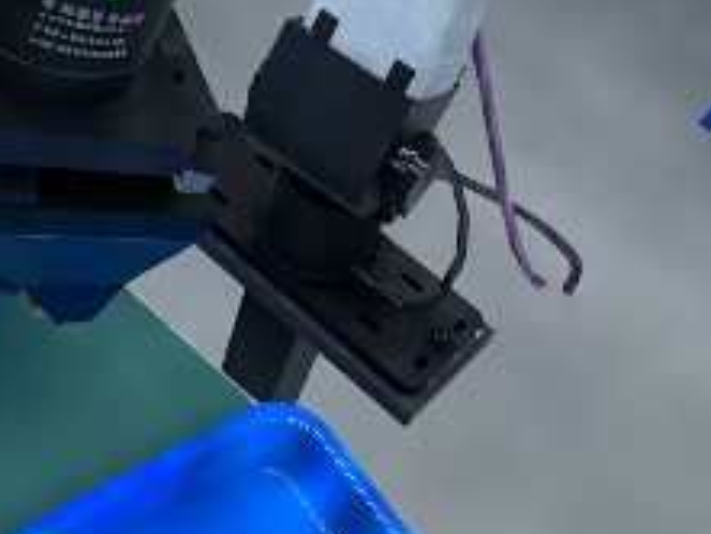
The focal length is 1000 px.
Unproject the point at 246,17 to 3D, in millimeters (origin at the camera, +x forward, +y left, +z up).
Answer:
(1837, 202, 456)

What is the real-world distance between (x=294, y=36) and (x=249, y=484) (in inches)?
7.95

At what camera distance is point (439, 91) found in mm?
431

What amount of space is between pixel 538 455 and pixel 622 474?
0.126m

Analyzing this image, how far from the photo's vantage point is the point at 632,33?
83.69 inches

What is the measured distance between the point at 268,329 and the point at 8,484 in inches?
7.68

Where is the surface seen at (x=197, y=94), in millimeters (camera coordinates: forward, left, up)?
(263, 42, 45)

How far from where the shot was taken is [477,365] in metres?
1.491

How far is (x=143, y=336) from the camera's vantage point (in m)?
0.495

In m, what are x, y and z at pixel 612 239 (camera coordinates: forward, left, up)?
(1.732, -0.436, 0.046)

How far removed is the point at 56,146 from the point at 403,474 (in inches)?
46.19

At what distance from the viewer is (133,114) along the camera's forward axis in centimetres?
23.6

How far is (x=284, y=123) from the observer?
17.12 inches

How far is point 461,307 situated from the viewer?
0.547 m

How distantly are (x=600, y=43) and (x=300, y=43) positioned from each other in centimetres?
177.0

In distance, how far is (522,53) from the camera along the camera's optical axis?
6.523 ft

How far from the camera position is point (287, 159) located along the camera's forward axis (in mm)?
447

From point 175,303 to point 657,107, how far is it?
3.559 ft
